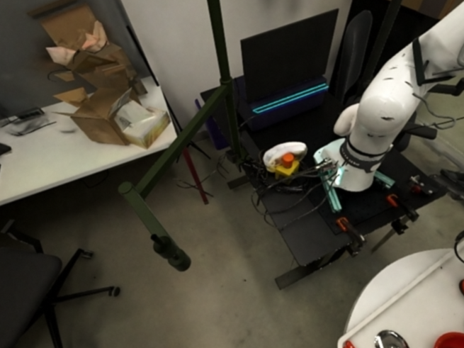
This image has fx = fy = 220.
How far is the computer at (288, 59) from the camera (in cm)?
90.6
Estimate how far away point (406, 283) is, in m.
0.722
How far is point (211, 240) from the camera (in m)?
1.623
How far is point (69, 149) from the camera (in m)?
1.240
